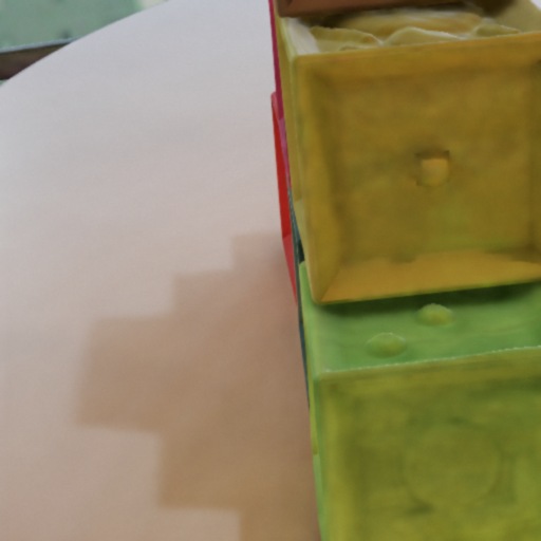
Of the spot at pixel (276, 538) and the spot at pixel (89, 444), the camera is farther from the spot at pixel (89, 444).
The distance from the camera to the spot at pixel (347, 496) is 23.1 centimeters.
Relative to the camera, the spot at pixel (3, 295) sits at a depth of 38.8 centimeters.
The camera sees the spot at pixel (414, 375) at a depth of 21.8 centimeters.
The spot at pixel (482, 186) has a depth from the camera of 23.9 centimeters.
The spot at pixel (412, 373) is at a depth of 21.8 centimeters.
